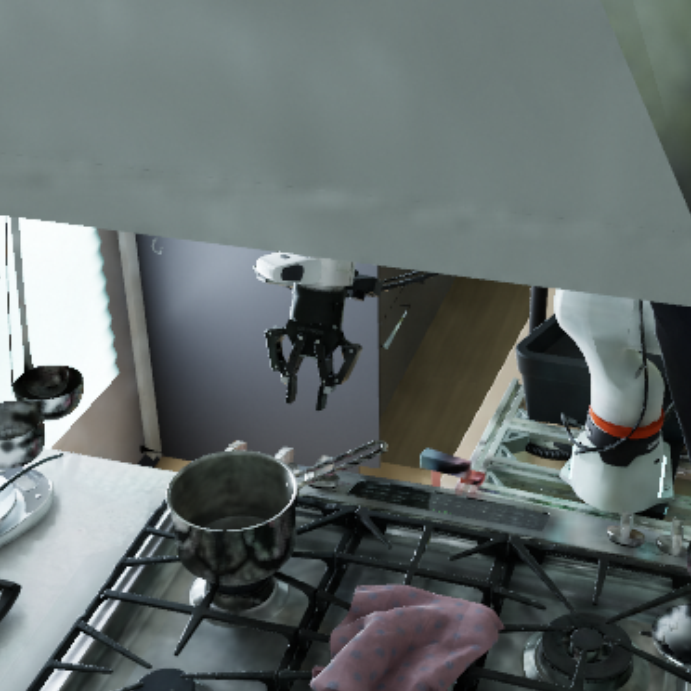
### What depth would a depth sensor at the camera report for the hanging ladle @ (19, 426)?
129cm.

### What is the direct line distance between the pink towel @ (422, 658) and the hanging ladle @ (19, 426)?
It comes to 55cm.

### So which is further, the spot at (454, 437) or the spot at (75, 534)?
The spot at (454, 437) is farther.

